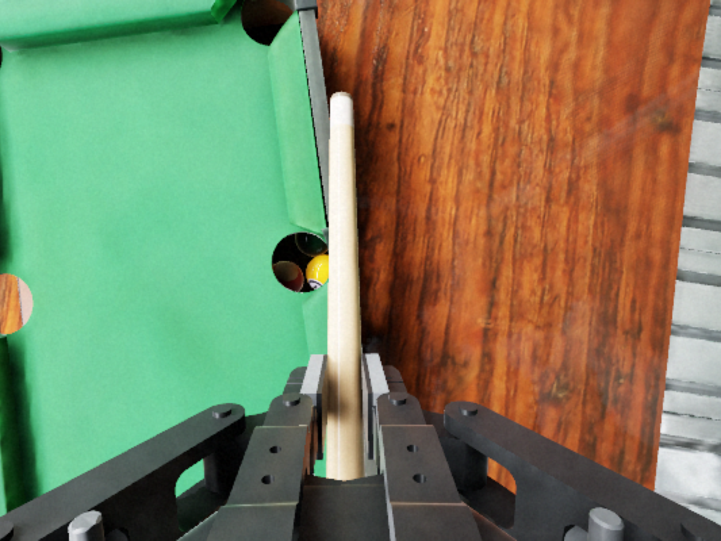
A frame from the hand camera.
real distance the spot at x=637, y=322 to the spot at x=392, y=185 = 20.4cm
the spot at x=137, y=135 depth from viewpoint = 21.7cm
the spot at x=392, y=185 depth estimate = 28.2cm
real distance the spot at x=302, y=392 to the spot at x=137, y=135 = 19.1cm
